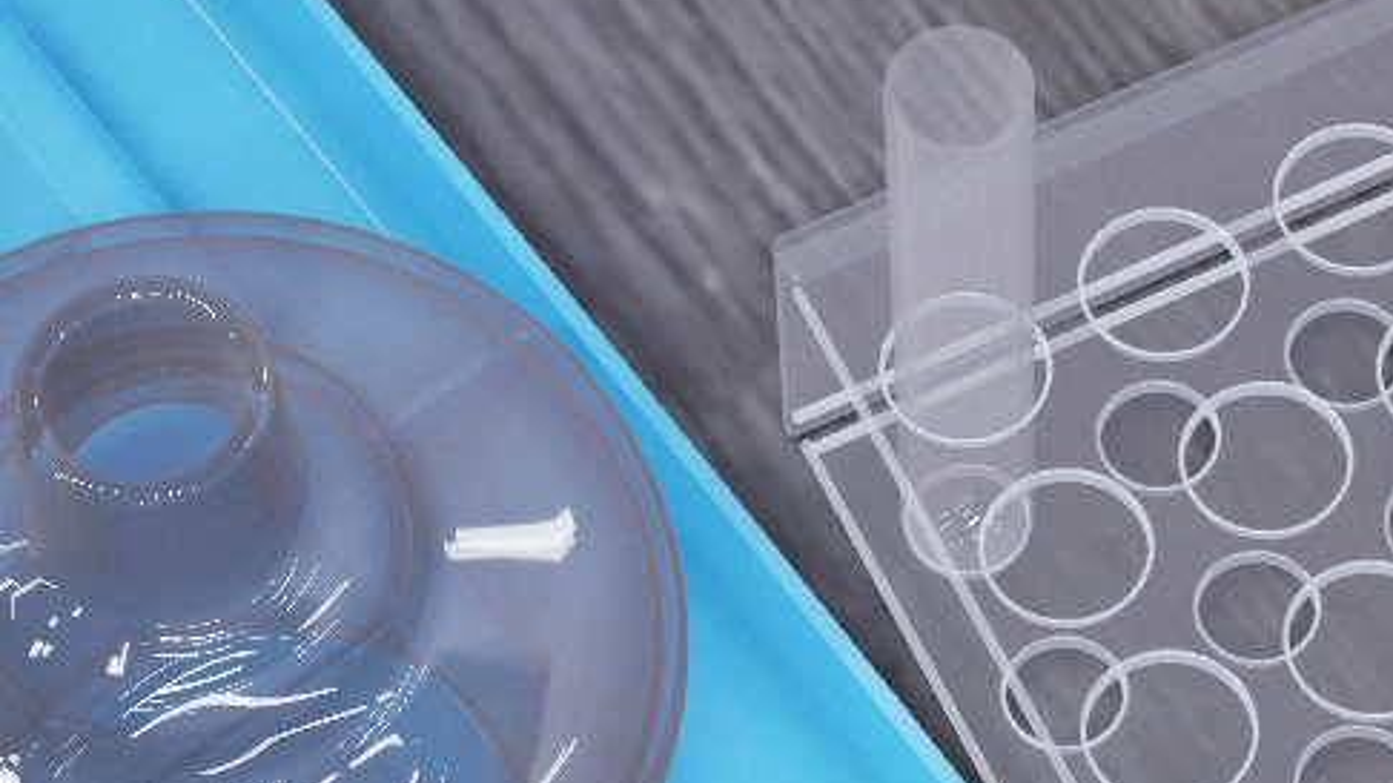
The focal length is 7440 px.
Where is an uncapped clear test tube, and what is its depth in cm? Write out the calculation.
Location: (970, 196)
Endpoints: (888, 232), (1034, 232)
Size in the image = 1034 - 888 = 146 px
Real size: about 1.2 cm
Distance = focal length * real size / size in the image = 7440 * 1.2 / 146 = 61.2 cm
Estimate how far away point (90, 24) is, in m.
0.680
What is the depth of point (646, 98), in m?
0.678
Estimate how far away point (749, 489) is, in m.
0.658
